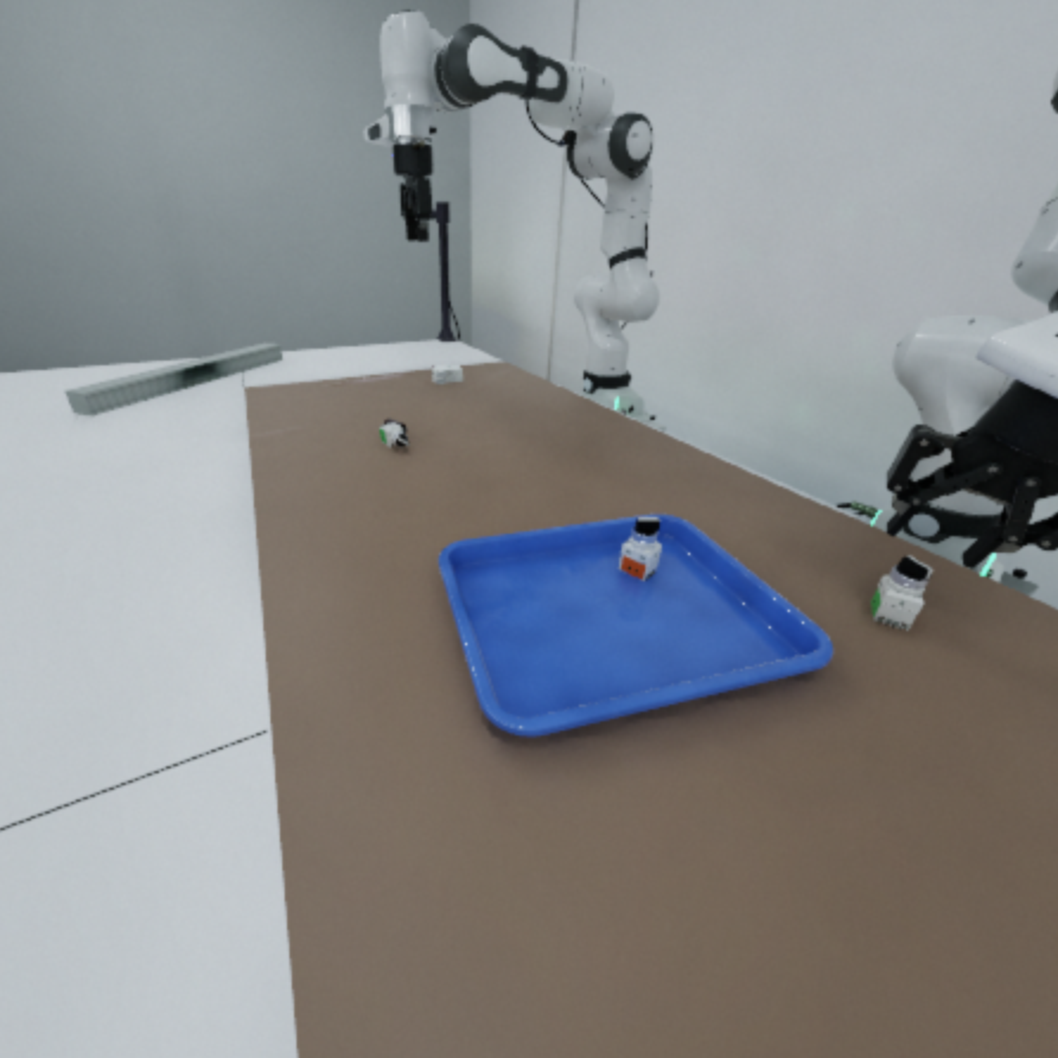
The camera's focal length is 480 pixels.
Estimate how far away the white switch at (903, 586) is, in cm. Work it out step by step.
Physical span ~ 7.5 cm
Edge pixels: (887, 625), (915, 559)
Apparent span = sqrt((915 - 887)**2 + (625 - 559)**2) = 72 px
Depth = focal length * physical span / apparent span = 480 * 7.5 / 72 = 50.0 cm
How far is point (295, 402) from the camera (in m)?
1.174
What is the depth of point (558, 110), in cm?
95.7
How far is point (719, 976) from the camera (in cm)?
25.8
